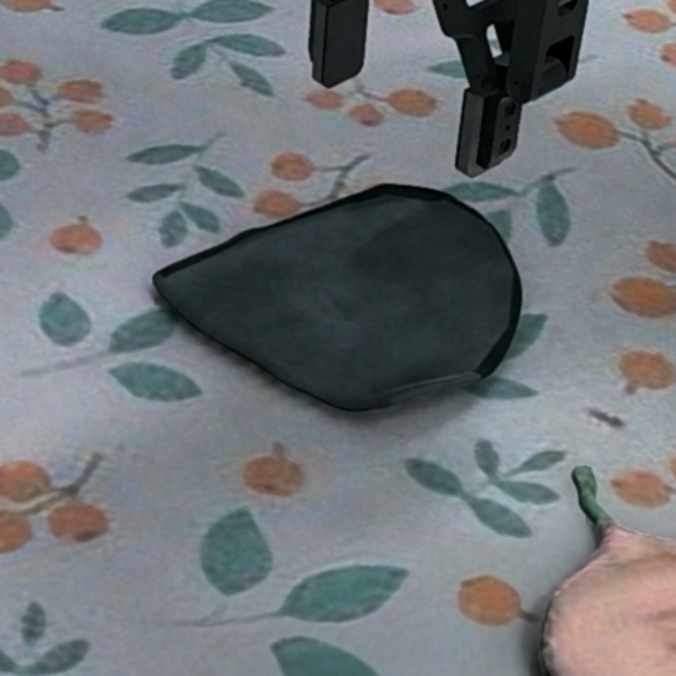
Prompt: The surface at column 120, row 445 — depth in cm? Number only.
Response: 96.3

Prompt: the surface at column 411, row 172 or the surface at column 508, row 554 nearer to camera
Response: surface at column 508, row 554

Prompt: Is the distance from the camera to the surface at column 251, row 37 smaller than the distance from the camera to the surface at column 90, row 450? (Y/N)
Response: N

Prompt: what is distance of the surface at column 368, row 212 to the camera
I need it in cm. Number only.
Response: 108.8

